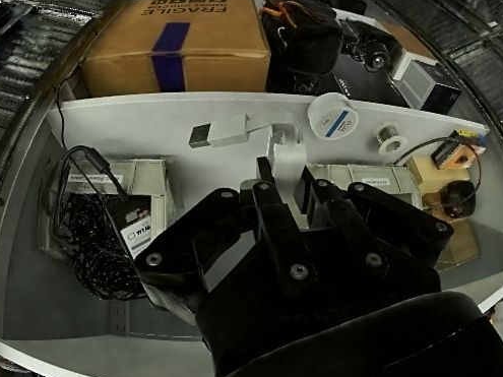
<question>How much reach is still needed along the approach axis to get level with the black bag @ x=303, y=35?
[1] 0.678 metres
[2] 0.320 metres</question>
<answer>2</answer>
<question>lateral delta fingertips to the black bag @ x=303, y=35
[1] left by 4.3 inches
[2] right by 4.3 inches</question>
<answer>2</answer>
